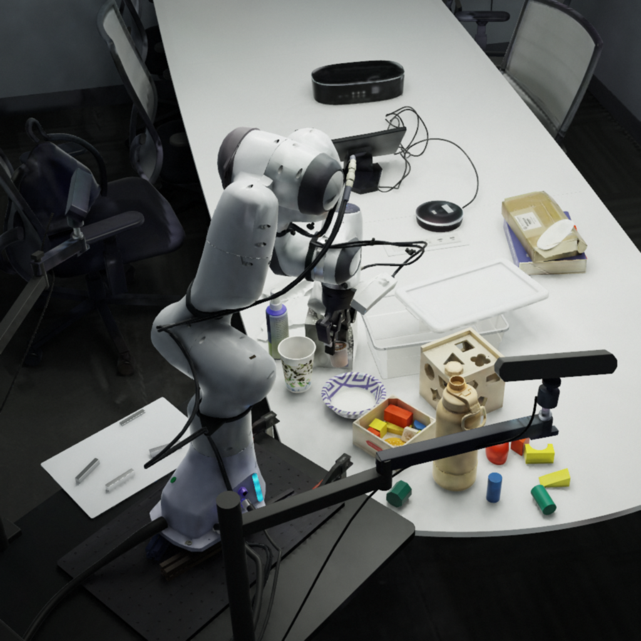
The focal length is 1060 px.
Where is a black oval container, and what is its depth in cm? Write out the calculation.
Pixel: (367, 81)
Opposite edges: (312, 86), (404, 78)
Apparent size = sqrt((404 - 312)**2 + (86 - 78)**2) = 92 px
Real size ~ 32.1 cm
Depth = focal length * real size / apparent size = 1060 * 32.1 / 92 = 369.8 cm
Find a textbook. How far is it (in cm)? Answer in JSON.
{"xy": [561, 265], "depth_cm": 283.0}
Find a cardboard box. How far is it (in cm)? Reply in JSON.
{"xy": [534, 208], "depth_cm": 294.0}
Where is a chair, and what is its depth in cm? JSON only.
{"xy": [132, 236], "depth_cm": 351.1}
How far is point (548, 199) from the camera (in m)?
2.965
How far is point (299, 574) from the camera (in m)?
1.894
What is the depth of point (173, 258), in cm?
420.9
